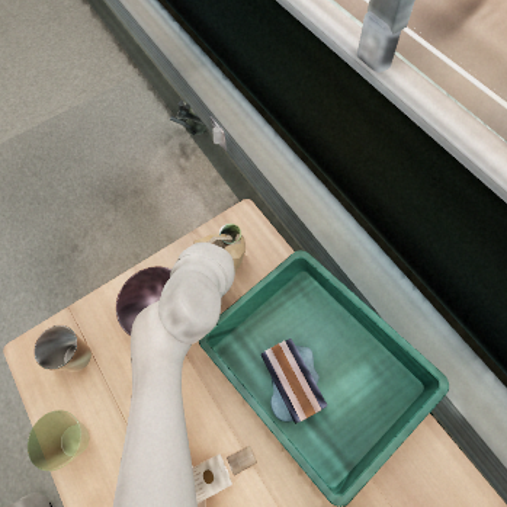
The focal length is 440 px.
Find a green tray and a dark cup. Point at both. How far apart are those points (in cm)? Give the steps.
Green tray: pixel (352, 436), depth: about 74.1 cm
Dark cup: pixel (54, 342), depth: about 80.1 cm
Offset in the image plane: about 55.0 cm
Depth offset = 80.1 - 74.1 = 6.0 cm
Straight-line distance = sqrt(offset in the image plane^2 + depth offset^2) = sqrt(55.0^2 + 6.0^2) = 55.3 cm
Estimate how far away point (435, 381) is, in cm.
71.9
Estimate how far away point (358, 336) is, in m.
0.82
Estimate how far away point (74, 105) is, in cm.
175.1
